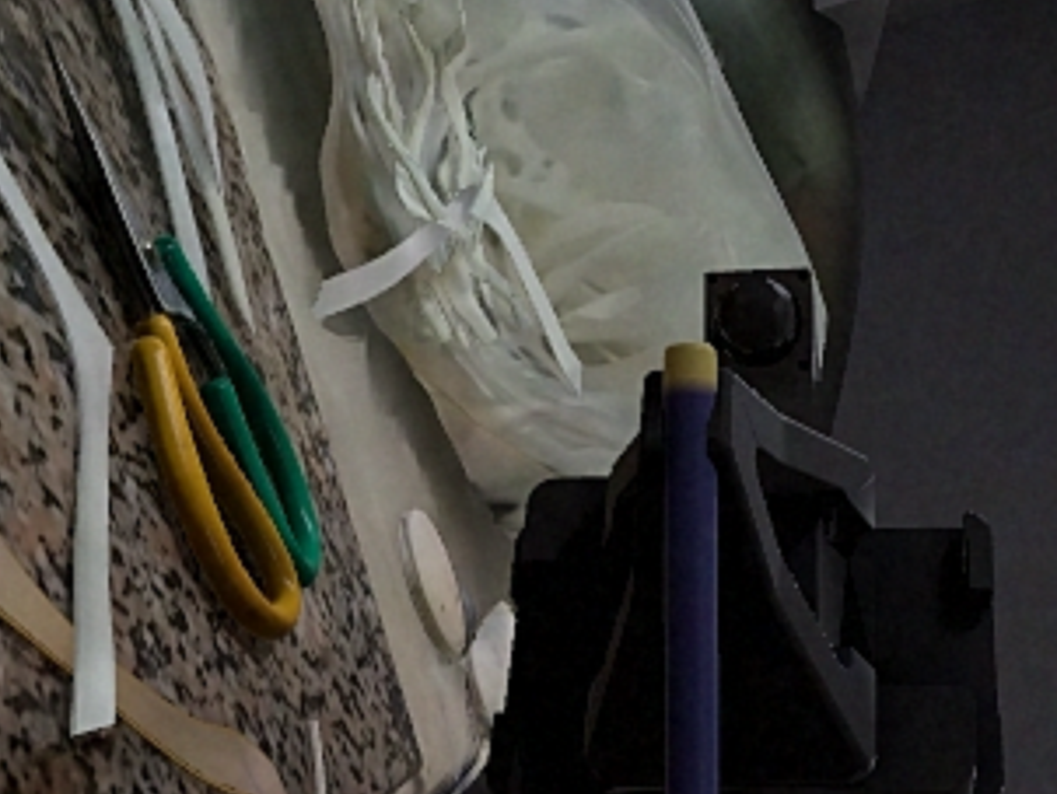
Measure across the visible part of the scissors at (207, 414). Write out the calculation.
Actual size ~ 17.1 cm
Edge pixels: (80, 94), (293, 628)
Size in the image = sqrt((293 - 80)**2 + (628 - 94)**2) = 575 px
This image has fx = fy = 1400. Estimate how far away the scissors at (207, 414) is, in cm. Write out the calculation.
Depth = focal length * actual size / size in the image = 1400 * 17.1 / 575 = 41.6 cm
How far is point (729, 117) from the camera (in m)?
0.985
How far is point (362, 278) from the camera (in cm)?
70.2
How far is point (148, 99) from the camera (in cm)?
47.4
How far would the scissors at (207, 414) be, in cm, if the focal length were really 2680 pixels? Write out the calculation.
Depth = focal length * actual size / size in the image = 2680 * 17.1 / 575 = 79.7 cm
